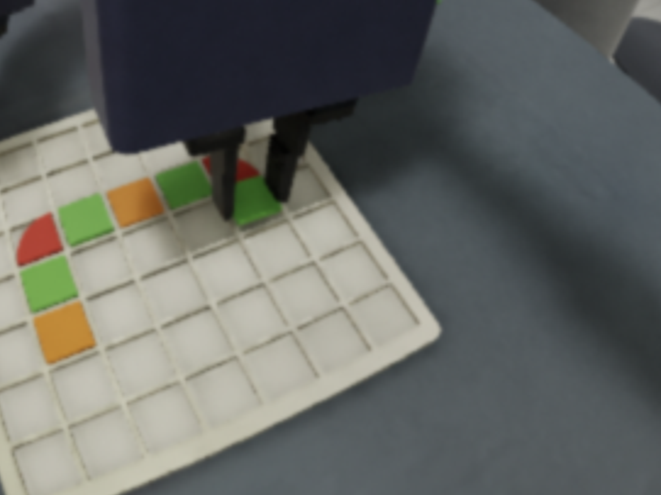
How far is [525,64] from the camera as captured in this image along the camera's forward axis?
1.457ft

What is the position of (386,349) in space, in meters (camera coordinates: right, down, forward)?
(0.028, 0.051, 0.293)

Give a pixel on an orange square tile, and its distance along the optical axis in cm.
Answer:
[137, 201], 31.8 cm

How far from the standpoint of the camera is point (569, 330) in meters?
0.32

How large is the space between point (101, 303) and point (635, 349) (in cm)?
29.4

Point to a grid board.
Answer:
[291, 296]

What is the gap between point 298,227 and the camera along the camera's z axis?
1.068 feet

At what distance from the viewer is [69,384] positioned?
0.26 m

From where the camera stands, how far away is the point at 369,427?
0.909 feet

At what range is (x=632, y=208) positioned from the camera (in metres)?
0.37

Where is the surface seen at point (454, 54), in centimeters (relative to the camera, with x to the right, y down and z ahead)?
(9.7, -14.7, 43.8)

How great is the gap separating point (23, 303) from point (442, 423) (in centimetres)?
21.7

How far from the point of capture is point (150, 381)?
0.27m

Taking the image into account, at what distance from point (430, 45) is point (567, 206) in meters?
0.17

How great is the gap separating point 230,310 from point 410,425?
105mm

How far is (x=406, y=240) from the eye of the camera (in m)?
0.34
